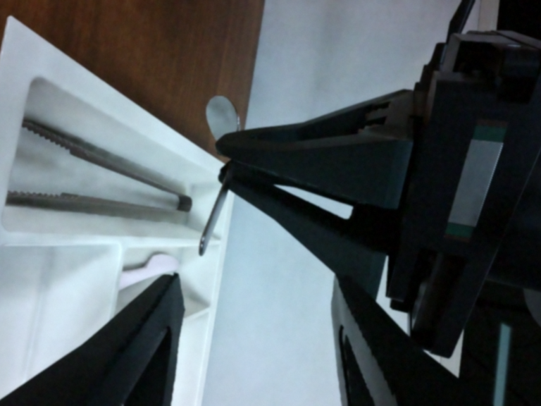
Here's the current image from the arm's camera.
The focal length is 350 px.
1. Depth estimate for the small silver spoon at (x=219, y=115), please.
20.4 cm
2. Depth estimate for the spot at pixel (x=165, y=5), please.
34.2 cm
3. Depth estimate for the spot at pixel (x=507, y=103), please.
8.2 cm
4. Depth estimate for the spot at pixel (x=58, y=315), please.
23.8 cm
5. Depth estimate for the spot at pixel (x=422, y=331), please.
12.8 cm
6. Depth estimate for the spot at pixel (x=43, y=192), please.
23.0 cm
